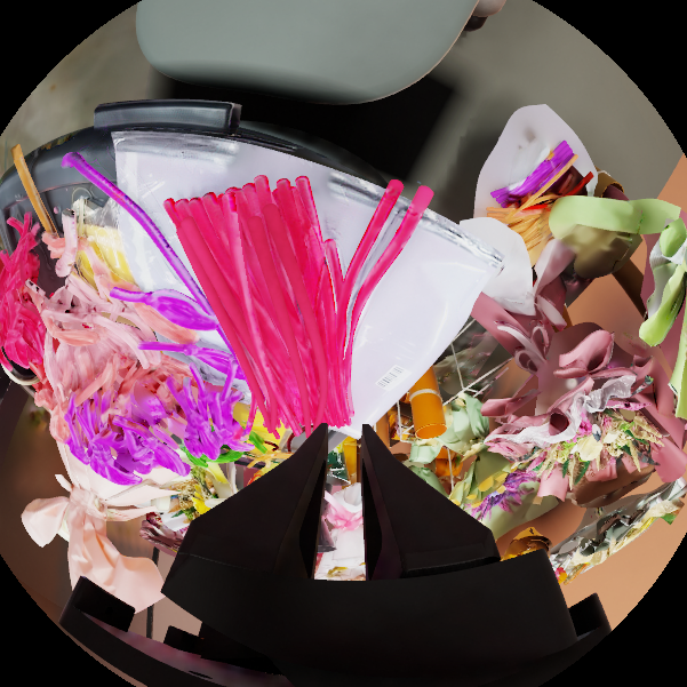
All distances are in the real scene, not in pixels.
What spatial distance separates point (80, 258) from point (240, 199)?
20.5 cm

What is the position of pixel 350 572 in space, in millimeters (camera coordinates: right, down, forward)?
(36, 981, 886)

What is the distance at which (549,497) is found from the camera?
0.561 m

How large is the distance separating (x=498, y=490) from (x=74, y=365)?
0.885 m

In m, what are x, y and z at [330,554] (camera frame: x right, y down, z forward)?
(-0.040, 0.748, 0.765)

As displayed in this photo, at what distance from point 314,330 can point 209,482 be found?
17.64 inches

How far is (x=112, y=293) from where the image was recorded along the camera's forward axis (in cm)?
17.2

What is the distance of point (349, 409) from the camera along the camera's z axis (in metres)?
0.301

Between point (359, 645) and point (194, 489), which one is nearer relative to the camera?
point (359, 645)

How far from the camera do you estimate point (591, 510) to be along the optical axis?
0.366 m

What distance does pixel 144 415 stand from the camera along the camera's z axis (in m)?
0.251

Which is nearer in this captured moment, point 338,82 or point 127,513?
point 338,82

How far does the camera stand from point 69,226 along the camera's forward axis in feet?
0.388

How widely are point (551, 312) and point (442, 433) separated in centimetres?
53.2

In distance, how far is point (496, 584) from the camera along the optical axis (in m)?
0.027

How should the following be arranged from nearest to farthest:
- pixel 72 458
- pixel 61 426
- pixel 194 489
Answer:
pixel 61 426 → pixel 72 458 → pixel 194 489

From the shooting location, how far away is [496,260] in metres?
0.154
